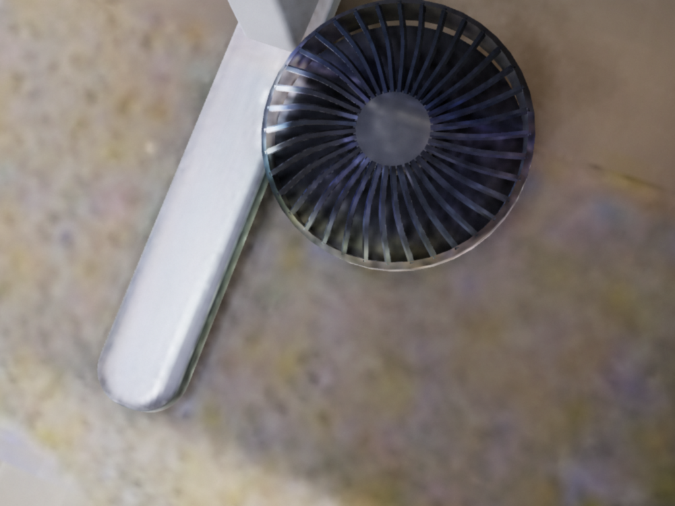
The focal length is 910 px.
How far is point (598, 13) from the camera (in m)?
0.766
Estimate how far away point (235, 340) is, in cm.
74.3
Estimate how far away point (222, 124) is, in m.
0.752
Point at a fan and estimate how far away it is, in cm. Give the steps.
Position in the image: (421, 142)
Opposite edges: (261, 135), (535, 135)
Span in pixels = 535 - 261 = 274 px
Physical span ~ 20.8 cm
Depth = focal length * physical span / span in pixels = 910 * 20.8 / 274 = 69.1 cm
